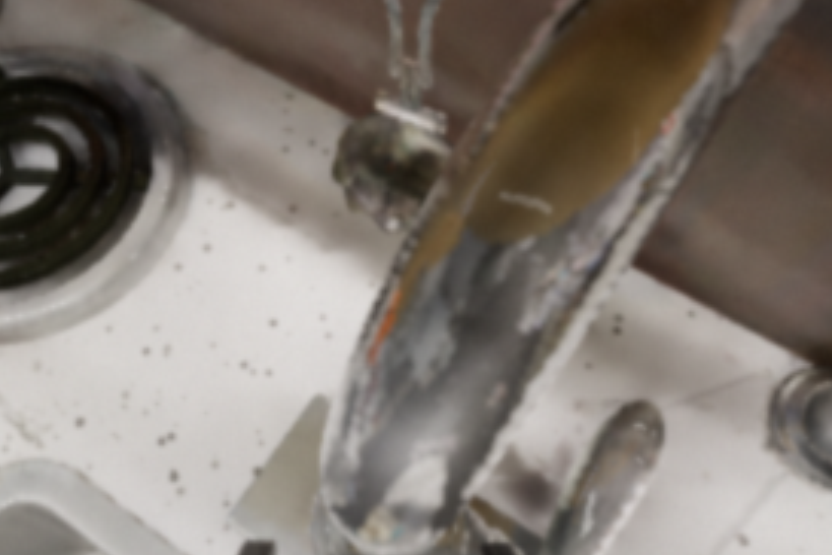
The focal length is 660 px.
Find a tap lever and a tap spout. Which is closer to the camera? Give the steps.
Tap lever: at (595, 513), depth ≈ 17.0 cm
Tap spout: at (623, 71), depth ≈ 4.8 cm
Depths: 4.8 < 17.0
Answer: tap spout
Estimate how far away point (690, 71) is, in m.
0.05
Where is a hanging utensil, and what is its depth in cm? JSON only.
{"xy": [391, 141], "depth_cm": 18.1}
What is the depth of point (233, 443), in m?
0.23
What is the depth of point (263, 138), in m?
0.28
